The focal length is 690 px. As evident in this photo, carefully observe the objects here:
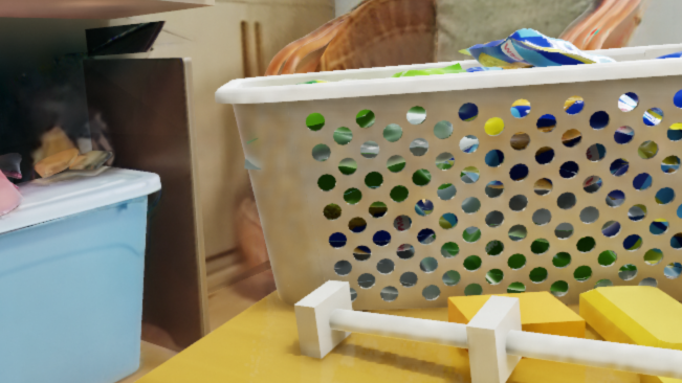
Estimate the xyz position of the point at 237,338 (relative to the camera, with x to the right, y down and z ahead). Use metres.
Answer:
(-0.047, 0.066, 0.308)

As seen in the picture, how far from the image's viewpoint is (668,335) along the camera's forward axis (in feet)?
0.91

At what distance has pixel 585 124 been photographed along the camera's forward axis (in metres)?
0.32

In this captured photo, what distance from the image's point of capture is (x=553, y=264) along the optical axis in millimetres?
350

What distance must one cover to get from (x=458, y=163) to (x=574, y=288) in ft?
0.27

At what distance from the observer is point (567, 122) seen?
1.032 ft

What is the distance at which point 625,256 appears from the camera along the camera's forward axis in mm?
340

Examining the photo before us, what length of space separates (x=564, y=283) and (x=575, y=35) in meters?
1.19

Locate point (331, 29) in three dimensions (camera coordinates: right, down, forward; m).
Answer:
(-0.030, -0.434, 1.855)

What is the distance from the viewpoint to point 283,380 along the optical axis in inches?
10.67

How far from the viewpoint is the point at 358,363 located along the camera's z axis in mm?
286

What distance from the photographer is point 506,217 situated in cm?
32.8

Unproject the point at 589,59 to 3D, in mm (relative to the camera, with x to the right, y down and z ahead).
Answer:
(110, -61, 338)

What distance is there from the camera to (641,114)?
12.45 inches

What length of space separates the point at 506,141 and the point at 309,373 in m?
0.13

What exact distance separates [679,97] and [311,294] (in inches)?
7.59

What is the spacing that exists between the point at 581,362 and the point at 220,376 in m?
0.13

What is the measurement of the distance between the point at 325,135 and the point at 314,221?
4.1 centimetres
